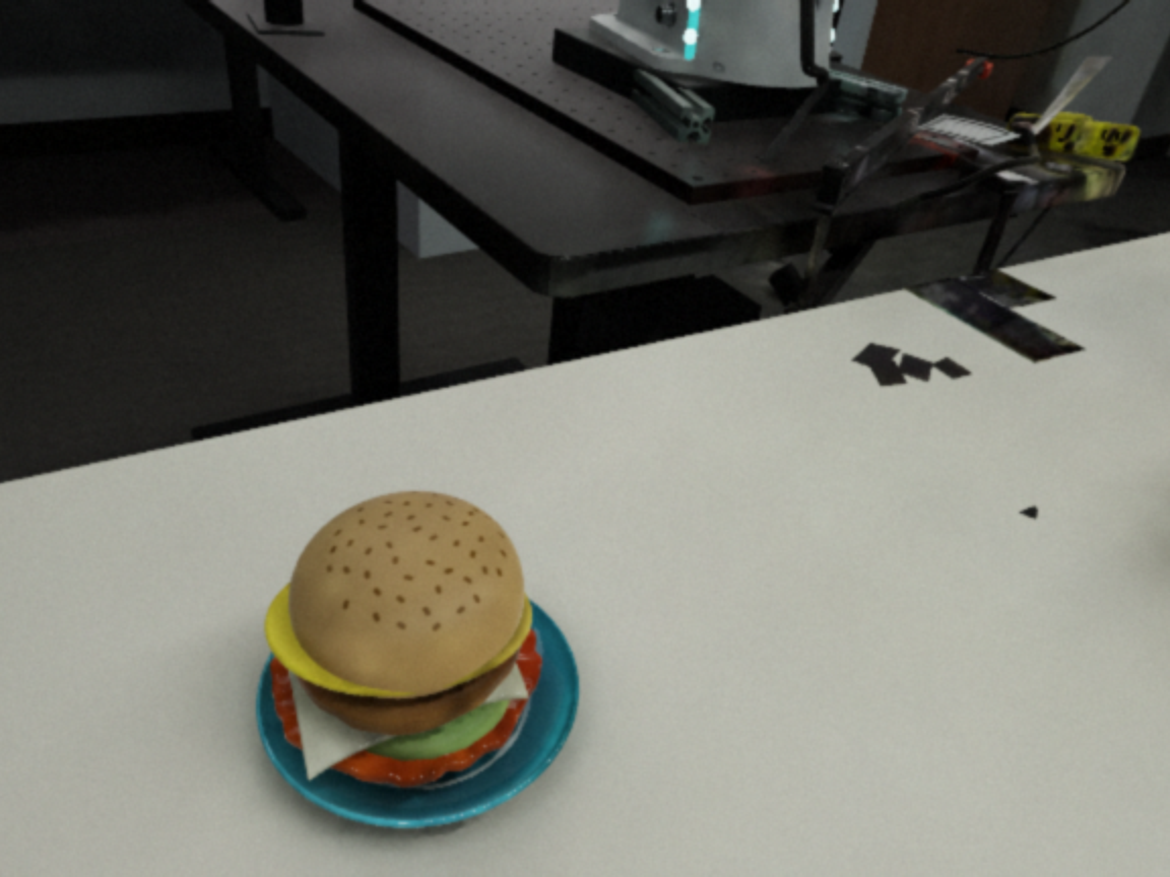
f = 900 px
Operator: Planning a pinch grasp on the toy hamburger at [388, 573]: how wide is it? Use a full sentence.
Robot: In reality, the toy hamburger at [388, 573] is 6.1 centimeters wide.
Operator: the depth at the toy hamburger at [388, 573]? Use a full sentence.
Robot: Seen from the camera, the toy hamburger at [388, 573] lies at a depth of 23.7 centimeters.
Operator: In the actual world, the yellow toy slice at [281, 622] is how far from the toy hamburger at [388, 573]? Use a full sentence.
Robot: The 3D distance between the yellow toy slice at [281, 622] and the toy hamburger at [388, 573] comes to 3.6 centimeters.
